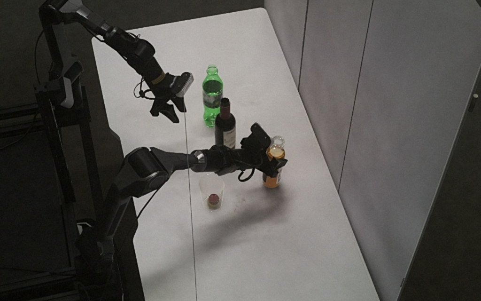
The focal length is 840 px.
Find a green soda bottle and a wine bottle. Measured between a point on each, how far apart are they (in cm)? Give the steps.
Green soda bottle: at (214, 92), depth ≈ 242.2 cm
Wine bottle: at (225, 118), depth ≈ 235.6 cm
Difference across the image ≈ 8.5 cm
Depth difference = 242.2 - 235.6 = 6.6 cm
Distance = sqrt(difference across the image^2 + depth difference^2) = sqrt(8.5^2 + 6.6^2) = 10.8 cm
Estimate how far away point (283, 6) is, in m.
2.621
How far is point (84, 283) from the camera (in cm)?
217.5
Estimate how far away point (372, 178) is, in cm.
208.6
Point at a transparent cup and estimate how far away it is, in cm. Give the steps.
Pixel: (209, 201)
Opposite edges: (211, 173), (211, 211)
Size in the image = 211 - 173 = 38 px
Actual size ≈ 11.2 cm
Depth = focal length * actual size / size in the image = 840 * 11.2 / 38 = 247.6 cm
